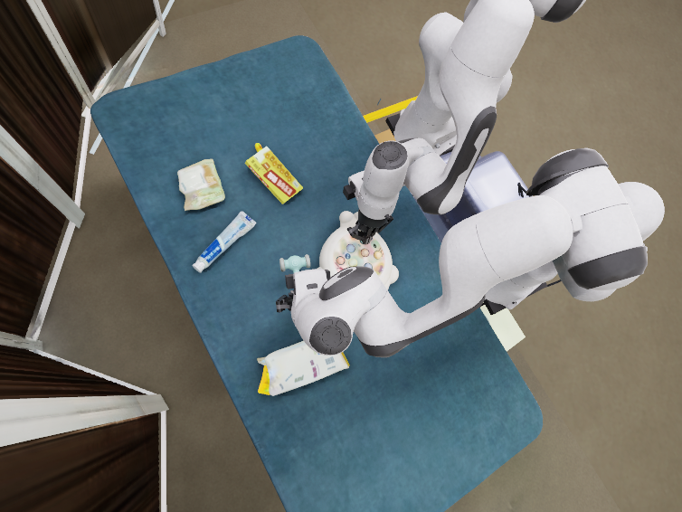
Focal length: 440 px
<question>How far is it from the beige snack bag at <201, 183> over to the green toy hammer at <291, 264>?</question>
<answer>347 millimetres</answer>
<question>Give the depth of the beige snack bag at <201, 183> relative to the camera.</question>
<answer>1165 millimetres</answer>
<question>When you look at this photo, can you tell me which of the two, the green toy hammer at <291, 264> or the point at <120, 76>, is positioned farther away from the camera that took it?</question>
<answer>the point at <120, 76></answer>
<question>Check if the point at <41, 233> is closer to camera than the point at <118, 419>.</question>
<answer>no</answer>
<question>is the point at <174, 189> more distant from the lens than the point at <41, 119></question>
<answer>no</answer>
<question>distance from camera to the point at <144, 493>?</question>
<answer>1275 millimetres</answer>
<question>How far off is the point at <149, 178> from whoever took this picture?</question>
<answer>1176 millimetres</answer>
